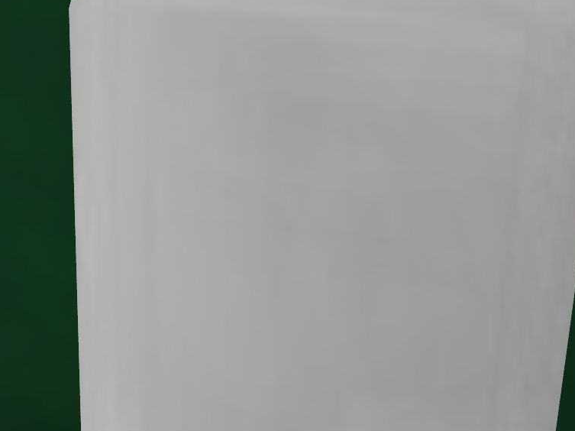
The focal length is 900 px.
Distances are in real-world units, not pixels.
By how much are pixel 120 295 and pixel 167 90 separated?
16 millimetres

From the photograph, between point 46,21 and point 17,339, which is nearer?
point 46,21

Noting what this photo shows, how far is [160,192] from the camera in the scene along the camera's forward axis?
2.64 inches

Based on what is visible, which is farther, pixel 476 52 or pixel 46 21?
pixel 46 21

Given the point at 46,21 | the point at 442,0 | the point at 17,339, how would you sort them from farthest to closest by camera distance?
the point at 17,339 > the point at 46,21 > the point at 442,0

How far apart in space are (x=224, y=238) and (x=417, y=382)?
0.019m

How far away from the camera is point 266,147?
66 mm

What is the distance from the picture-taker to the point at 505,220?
0.219 ft

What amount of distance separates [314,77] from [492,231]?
0.69 inches

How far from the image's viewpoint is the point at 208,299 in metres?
0.069

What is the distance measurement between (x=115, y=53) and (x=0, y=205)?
0.261ft

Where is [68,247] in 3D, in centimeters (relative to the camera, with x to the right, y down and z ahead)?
(-3.4, 0.5, 14.0)

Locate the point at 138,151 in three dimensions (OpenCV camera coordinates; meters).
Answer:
(-0.011, -0.005, 0.066)

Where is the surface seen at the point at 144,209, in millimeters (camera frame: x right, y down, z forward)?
(-11, 0, 68)

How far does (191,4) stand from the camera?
64 mm

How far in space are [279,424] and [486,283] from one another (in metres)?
0.020

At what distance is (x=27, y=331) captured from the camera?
146 millimetres

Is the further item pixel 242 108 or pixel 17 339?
pixel 17 339

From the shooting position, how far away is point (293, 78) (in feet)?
0.212

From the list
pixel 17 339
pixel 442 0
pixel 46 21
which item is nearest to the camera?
pixel 442 0

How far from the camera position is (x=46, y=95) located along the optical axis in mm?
130

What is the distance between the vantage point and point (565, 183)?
6.7 centimetres
